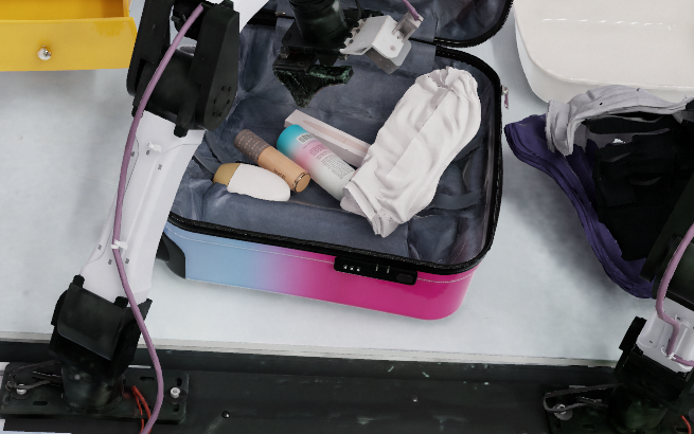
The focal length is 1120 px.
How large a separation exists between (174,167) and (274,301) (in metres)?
0.304

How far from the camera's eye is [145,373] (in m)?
1.263

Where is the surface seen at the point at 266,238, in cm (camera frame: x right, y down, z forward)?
(-9.2, 2.5, 128.1)

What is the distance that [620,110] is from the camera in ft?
4.482

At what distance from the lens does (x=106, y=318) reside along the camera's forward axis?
1.139m

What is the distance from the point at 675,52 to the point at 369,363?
32.63 inches

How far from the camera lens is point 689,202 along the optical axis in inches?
38.01

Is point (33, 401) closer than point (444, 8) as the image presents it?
Yes

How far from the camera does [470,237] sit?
1.367m

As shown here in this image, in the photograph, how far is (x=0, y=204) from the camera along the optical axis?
1.431m

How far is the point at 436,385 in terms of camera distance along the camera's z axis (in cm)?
130.9

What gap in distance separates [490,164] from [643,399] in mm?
358

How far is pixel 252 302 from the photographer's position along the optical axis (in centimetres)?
136.7

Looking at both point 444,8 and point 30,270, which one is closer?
point 30,270

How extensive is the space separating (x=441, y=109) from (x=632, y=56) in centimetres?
51.4

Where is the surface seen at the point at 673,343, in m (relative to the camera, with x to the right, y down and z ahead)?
(0.318, 0.123, 1.096)

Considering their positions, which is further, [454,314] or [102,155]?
[102,155]
